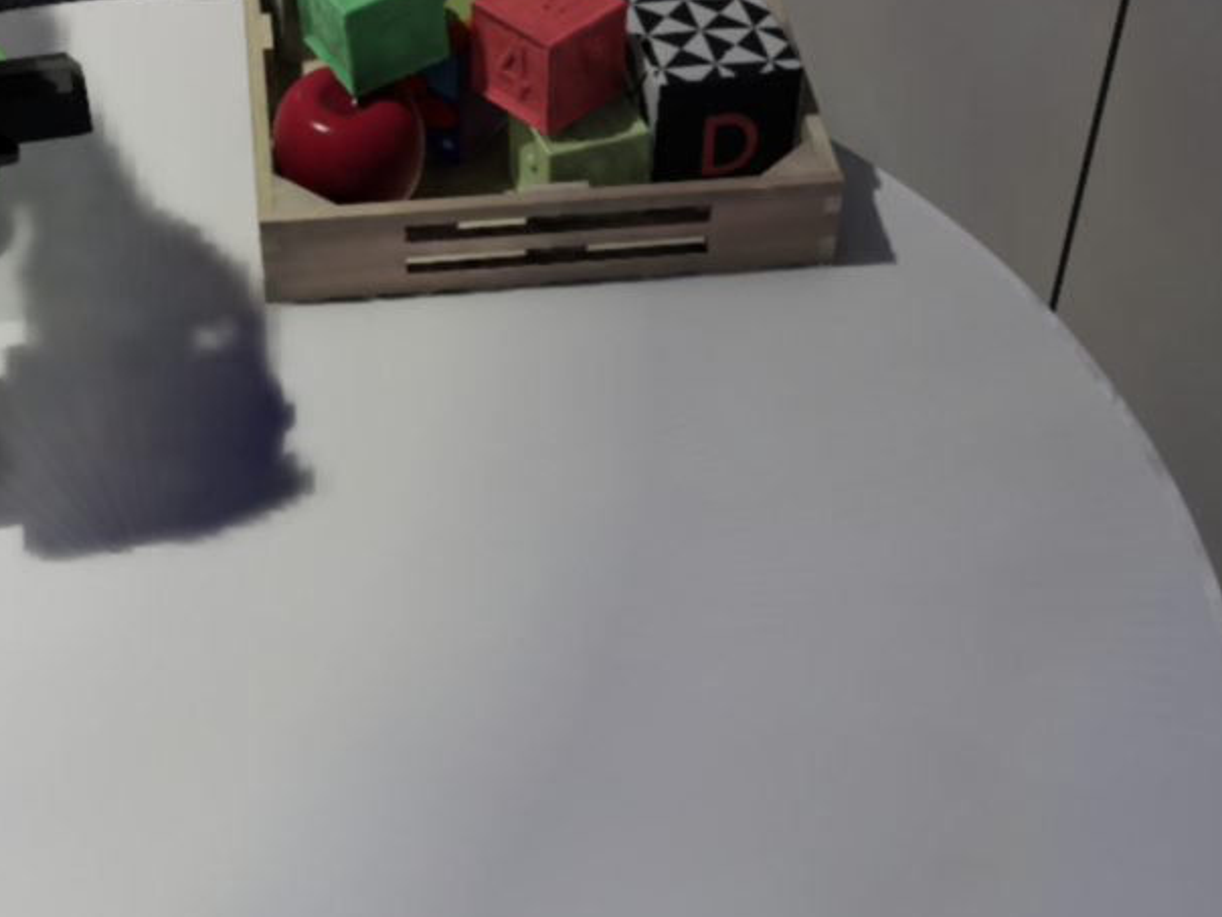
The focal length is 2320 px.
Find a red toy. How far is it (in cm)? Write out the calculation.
Pixel: (549, 59)
Edges: (471, 46), (624, 46)
Size in the image = 624 − 471 = 153 px
Physical size ≈ 7.5 cm
Distance = focal length × physical size ÷ size in the image = 2320 × 7.5 ÷ 153 = 113.7 cm
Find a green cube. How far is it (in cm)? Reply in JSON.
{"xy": [395, 15], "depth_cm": 110.2}
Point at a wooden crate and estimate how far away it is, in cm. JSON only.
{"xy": [405, 243], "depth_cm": 110.4}
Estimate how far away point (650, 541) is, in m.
1.016
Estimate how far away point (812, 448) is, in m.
1.059
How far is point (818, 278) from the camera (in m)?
1.143
